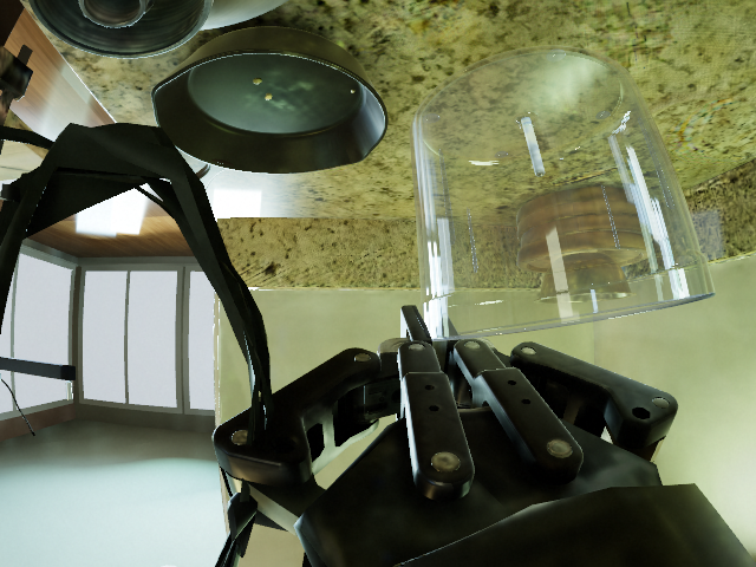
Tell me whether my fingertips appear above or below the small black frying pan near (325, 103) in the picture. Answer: Below.
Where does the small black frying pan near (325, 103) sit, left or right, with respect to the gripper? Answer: Left.
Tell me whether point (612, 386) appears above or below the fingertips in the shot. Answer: Below.
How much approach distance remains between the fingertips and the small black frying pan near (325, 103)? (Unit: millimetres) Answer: 135 mm.
